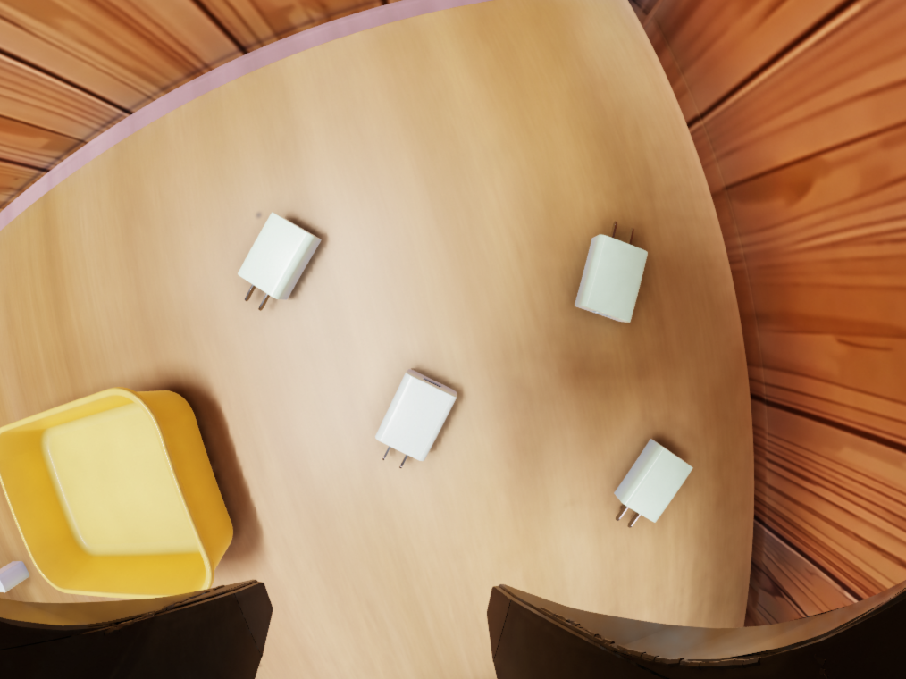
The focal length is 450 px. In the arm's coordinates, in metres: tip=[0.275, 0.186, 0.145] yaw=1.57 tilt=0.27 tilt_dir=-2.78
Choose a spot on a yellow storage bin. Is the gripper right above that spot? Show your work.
Yellow storage bin: pixel (83, 526)
Spot straight below the gripper: (426, 407)
Offset right in the picture ≈ -0.345 m
Offset up in the picture ≈ -0.146 m
Picture right, in the arm's axes = (cos(yaw), sin(yaw)) = (cos(1.57), sin(1.57)) = (0.001, 1.000)
Picture up, in the arm's axes = (-sin(yaw), cos(yaw)) = (-1.000, 0.001)
Move = offset right * picture right + offset up * picture up = -0.345 * (0.001, 1.000) + (-0.146) * (-1.000, 0.001) = (0.146, -0.345) m
Goal = tip + move = (0.275, 0.186) + (0.146, -0.345) = (0.421, -0.159) m
Distance to move = sqrt(0.146^2 + (-0.345)^2) = 0.375 m
Lined up (within 0.02 m)? 0.375 >= 0.02, so no
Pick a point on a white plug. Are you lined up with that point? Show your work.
White plug: pixel (657, 477)
Spot straight below the gripper: (426, 407)
Offset right in the picture ≈ 0.159 m
Offset up in the picture ≈ -0.048 m
Picture right, in the arm's axes = (cos(yaw), sin(yaw)) = (cos(1.57), sin(1.57)) = (0.001, 1.000)
Picture up, in the arm's axes = (-sin(yaw), cos(yaw)) = (-1.000, 0.001)
Move = offset right * picture right + offset up * picture up = 0.159 * (0.001, 1.000) + (-0.048) * (-1.000, 0.001) = (0.048, 0.159) m
Goal = tip + move = (0.275, 0.186) + (0.048, 0.159) = (0.323, 0.345) m
Distance to move = sqrt(0.048^2 + 0.159^2) = 0.166 m
Lined up (within 0.02 m)? 0.166 >= 0.02, so no
